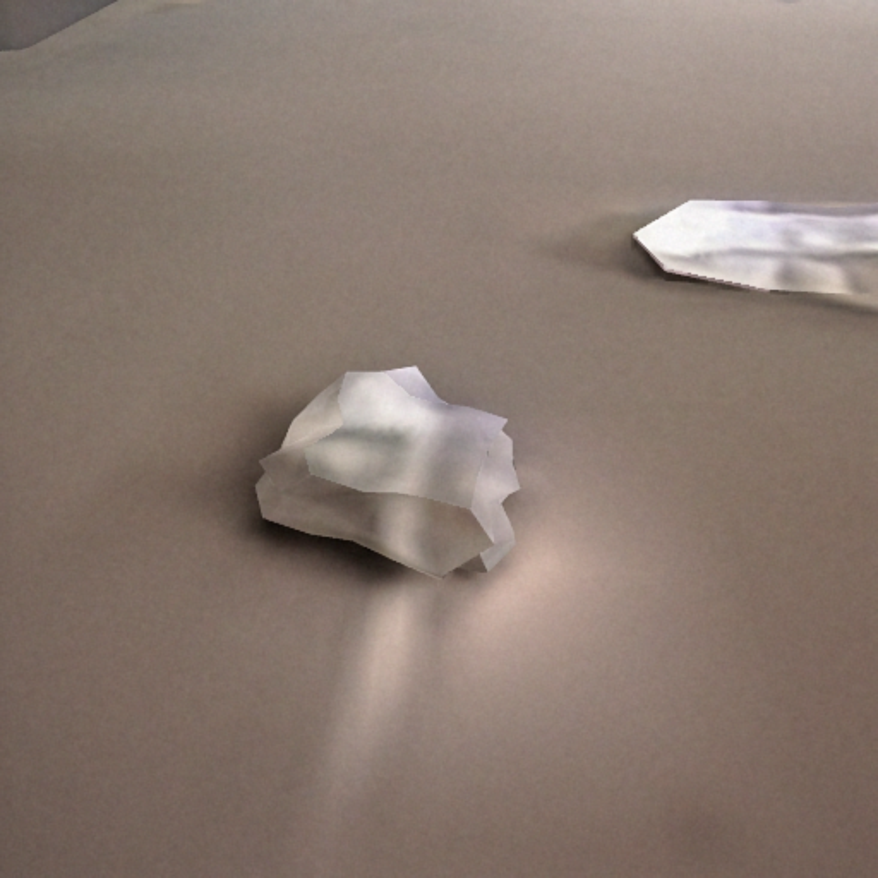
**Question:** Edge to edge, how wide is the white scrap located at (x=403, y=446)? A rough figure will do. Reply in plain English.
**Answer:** The real width of the white scrap located at (x=403, y=446) is roughly 5 cm.

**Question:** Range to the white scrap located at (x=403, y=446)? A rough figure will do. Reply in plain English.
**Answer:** The camera is separated from the white scrap located at (x=403, y=446) by 14 cm.

